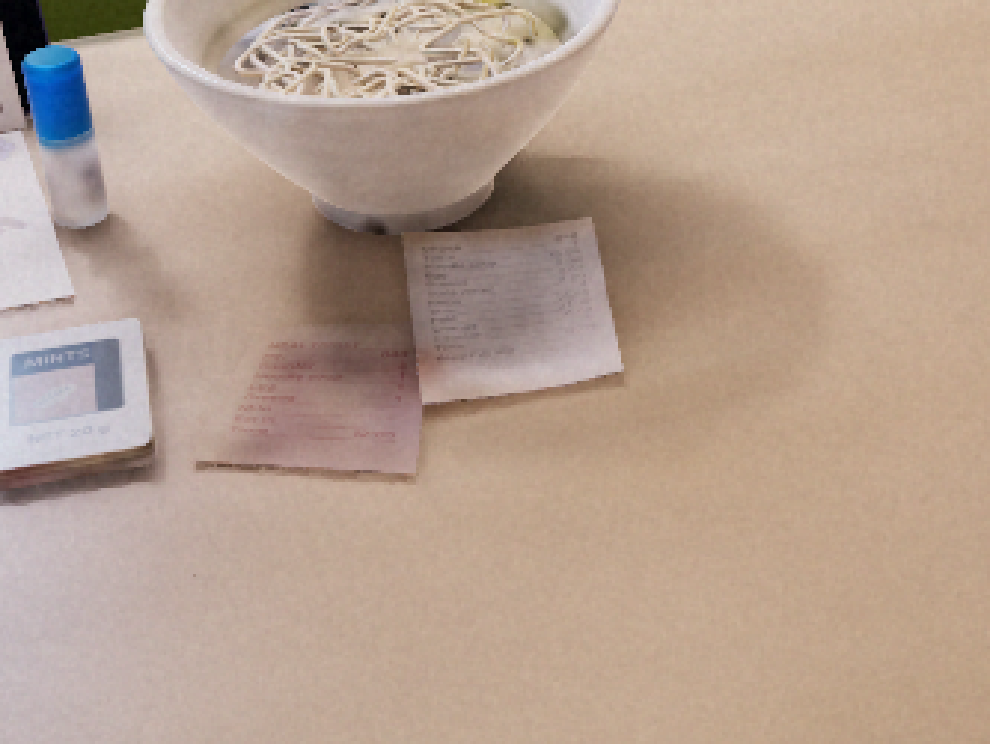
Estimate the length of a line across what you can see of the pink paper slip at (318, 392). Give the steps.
Real size ≈ 8.0 cm
Endpoints: (226, 387), (421, 399)
Apparent size = √((421 − 226)² + (399 − 387)²) = 195 px
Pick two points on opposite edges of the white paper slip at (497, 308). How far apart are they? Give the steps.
Real size ≈ 8.1 cm
Endpoints: (413, 319), (605, 296)
Apparent size = √((605 − 413)² + (319 − 296)²) = 193 px
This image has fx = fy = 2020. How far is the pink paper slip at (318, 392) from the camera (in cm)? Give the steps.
Distance from the camera = focal length × real size ÷ apparent size = 2020 × 8.0 ÷ 195 = 82.9 cm
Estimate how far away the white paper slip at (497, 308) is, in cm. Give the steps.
Distance from the camera = focal length × real size ÷ apparent size = 2020 × 8.1 ÷ 193 = 84.8 cm
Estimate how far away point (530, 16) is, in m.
0.927
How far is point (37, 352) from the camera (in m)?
0.814
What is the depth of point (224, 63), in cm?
90.3
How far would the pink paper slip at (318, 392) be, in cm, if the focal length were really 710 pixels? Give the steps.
Distance from the camera = focal length × real size ÷ apparent size = 710 × 8.0 ÷ 195 = 29.1 cm
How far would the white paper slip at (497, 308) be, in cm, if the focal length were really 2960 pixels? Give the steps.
Distance from the camera = focal length × real size ÷ apparent size = 2960 × 8.1 ÷ 193 = 124.2 cm
